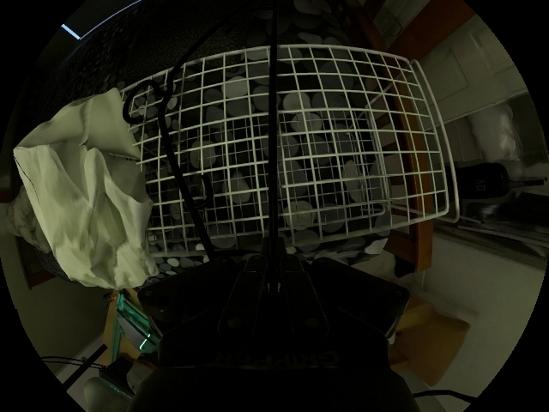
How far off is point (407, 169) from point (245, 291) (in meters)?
0.563

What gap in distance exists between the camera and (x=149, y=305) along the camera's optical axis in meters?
0.061

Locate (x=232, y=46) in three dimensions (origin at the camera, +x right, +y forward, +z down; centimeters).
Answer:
(-13.0, 43.6, -48.5)

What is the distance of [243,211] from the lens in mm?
540

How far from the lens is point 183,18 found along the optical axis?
0.359m

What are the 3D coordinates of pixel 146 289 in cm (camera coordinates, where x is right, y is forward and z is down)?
(-5.9, 6.9, 3.9)

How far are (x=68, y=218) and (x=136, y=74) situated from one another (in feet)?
2.218

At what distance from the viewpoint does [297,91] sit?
180 mm

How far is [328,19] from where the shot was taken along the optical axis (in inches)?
18.85

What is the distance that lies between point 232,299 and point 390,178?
64.8 centimetres

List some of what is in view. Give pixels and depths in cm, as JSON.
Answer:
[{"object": "white cloth", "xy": [67, 181], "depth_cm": 11.8}, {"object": "wire shelf", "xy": [385, 227], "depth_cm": 17.9}, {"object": "black clothes hanger", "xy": [208, 201], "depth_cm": 15.2}]

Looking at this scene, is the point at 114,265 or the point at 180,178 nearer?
the point at 180,178

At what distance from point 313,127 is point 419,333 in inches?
53.26

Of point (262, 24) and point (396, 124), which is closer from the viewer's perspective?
point (396, 124)

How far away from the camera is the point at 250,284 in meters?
0.077

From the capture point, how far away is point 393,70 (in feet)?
1.197

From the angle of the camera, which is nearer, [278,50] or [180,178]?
[180,178]

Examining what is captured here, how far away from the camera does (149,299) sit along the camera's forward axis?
6.4 cm
